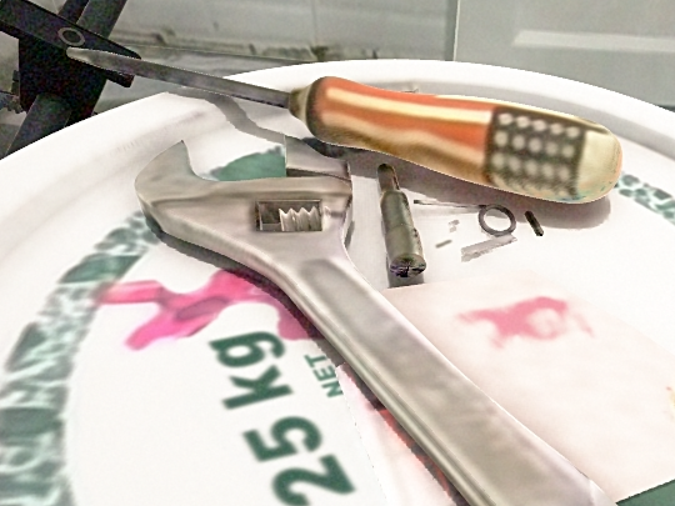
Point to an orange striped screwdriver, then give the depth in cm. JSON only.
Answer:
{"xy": [584, 149], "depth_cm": 19.0}

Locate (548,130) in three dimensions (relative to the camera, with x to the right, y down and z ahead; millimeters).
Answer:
(73, -42, 195)

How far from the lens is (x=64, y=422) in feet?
0.514

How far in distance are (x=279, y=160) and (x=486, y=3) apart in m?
0.780

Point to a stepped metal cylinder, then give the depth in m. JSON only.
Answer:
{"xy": [398, 236], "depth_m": 0.191}

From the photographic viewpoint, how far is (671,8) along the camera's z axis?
864 mm

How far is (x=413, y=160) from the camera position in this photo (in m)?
0.221

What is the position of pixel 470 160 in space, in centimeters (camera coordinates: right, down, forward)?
(4.9, -3.2, 20.6)

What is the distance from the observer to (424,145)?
0.212 meters

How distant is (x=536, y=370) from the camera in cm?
15.8

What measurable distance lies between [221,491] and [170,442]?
0.062 feet

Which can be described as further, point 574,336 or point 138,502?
point 574,336

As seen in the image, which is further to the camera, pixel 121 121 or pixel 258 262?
pixel 121 121

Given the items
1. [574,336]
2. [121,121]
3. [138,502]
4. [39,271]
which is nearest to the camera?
[138,502]

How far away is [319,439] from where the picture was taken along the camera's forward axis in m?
0.149

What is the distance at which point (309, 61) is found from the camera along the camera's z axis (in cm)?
112.2

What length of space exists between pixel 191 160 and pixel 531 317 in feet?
0.446

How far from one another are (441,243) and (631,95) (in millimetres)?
928

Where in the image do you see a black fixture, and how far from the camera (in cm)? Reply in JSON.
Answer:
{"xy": [43, 84], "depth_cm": 45.3}

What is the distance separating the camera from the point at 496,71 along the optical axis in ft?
0.874
